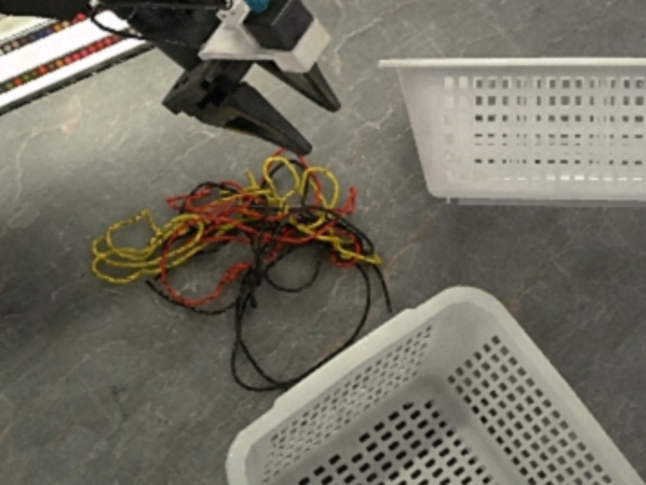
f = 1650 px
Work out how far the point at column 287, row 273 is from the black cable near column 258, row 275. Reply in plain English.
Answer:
The estimated distance from the black cable near column 258, row 275 to the point at column 287, row 273 is 5 cm.
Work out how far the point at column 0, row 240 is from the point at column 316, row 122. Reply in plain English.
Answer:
The estimated distance from the point at column 316, row 122 to the point at column 0, row 240 is 29 cm.
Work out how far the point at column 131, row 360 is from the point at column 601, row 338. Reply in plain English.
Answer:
The estimated distance from the point at column 601, row 338 to the point at column 131, row 360 is 41 cm.
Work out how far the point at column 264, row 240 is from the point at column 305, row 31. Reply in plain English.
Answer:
The estimated distance from the point at column 305, row 31 to the point at column 264, row 240 is 29 cm.
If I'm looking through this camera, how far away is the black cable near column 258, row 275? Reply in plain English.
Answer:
Seen from the camera, the black cable near column 258, row 275 lies at a depth of 130 cm.
